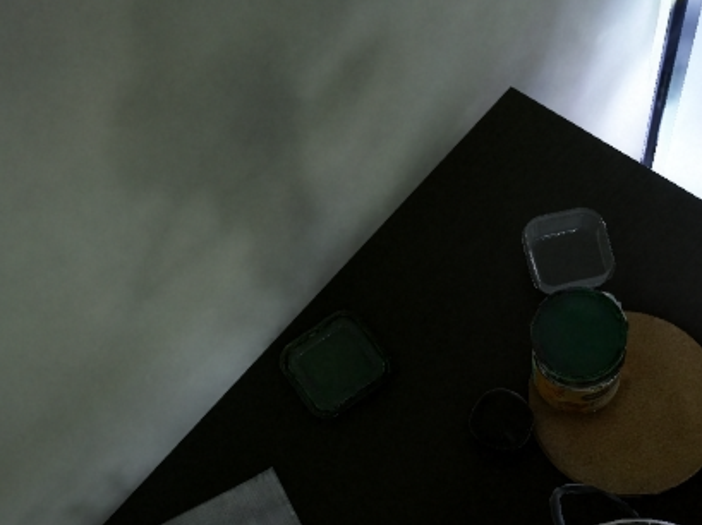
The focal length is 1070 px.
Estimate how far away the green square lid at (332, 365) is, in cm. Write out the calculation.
True span ≈ 9.3 cm
Edge pixels: (297, 391), (374, 336)
Span in the image = √((374 - 297)² + (391 - 336)²) = 95 px
Depth = focal length × true span / span in the image = 1070 × 9.3 / 95 = 104.7 cm
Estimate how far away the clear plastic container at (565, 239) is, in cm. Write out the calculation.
True span ≈ 8.8 cm
Edge pixels: (527, 260), (609, 241)
Span in the image = √((609 - 527)² + (260 - 241)²) = 84 px
Depth = focal length × true span / span in the image = 1070 × 8.8 / 84 = 112.1 cm
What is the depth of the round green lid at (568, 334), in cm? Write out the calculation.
True span ≈ 8.8 cm
Edge pixels: (530, 334), (628, 334)
Span in the image = 628 - 530 = 98 px
Depth = focal length × true span / span in the image = 1070 × 8.8 / 98 = 96.1 cm
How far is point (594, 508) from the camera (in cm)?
97.6
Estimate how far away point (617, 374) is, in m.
0.958
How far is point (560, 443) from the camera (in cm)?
99.6
